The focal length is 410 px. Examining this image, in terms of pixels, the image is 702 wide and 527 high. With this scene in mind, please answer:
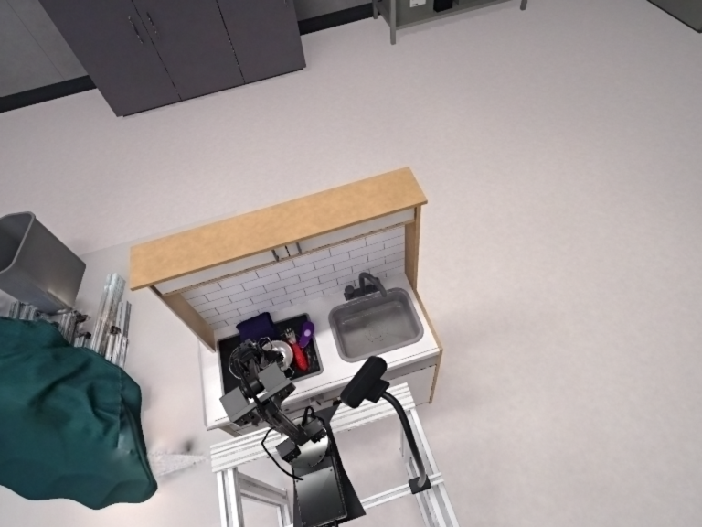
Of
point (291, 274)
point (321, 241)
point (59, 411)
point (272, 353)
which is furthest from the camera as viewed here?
point (59, 411)

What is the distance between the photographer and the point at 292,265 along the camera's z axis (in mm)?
1078

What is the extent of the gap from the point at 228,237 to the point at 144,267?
0.579 ft

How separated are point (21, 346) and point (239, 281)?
1.317 metres

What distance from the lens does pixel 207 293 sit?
106.9cm

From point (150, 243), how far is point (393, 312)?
694mm

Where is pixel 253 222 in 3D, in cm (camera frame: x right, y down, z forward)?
(-20.6, -8.6, 87.4)

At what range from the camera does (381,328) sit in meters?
1.224

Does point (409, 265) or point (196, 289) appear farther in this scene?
point (409, 265)

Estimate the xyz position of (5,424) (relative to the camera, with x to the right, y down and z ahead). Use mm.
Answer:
(-1296, 603, 1555)

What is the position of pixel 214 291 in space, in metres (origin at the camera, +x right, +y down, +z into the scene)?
(-0.354, 0.072, 1.071)

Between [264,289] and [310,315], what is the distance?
0.165m

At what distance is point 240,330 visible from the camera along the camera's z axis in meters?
1.191

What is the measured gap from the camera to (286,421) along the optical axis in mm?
690

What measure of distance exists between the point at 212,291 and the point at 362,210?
471mm

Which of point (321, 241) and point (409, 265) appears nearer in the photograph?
point (321, 241)

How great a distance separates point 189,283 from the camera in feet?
2.990

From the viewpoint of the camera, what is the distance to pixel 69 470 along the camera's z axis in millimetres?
1442

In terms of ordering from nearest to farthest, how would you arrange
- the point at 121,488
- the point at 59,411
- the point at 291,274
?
1. the point at 291,274
2. the point at 121,488
3. the point at 59,411

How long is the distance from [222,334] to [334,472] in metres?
0.531

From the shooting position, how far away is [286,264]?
106.8 centimetres

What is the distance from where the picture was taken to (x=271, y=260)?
93.0cm

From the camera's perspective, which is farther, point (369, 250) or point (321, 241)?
point (369, 250)
